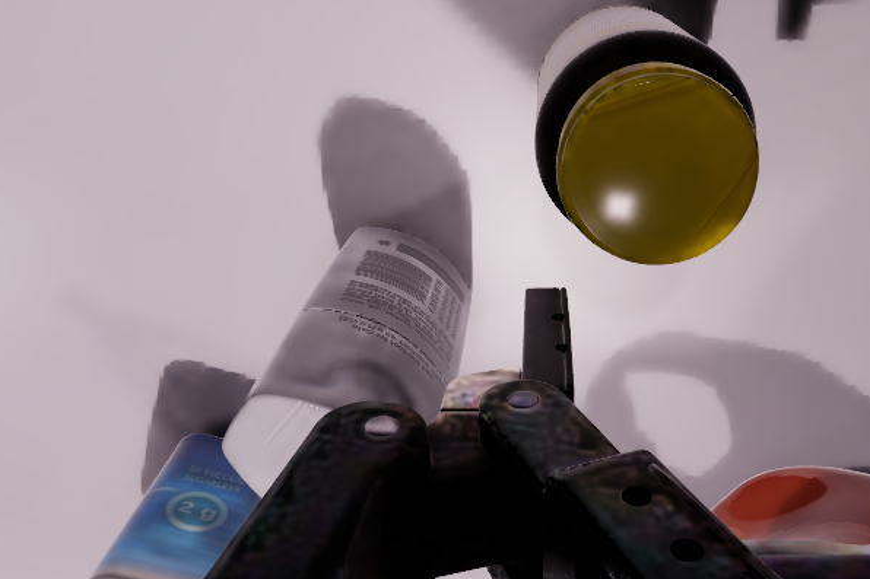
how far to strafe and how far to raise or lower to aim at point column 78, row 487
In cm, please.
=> 20.0 cm to the left / 12.9 cm down
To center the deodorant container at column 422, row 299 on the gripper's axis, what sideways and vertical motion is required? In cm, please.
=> 6.5 cm to the left / 3.3 cm down
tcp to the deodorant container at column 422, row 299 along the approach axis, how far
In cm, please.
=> 8.6 cm
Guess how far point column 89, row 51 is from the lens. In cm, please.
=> 28.7 cm
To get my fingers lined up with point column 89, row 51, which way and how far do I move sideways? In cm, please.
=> 17.1 cm to the left
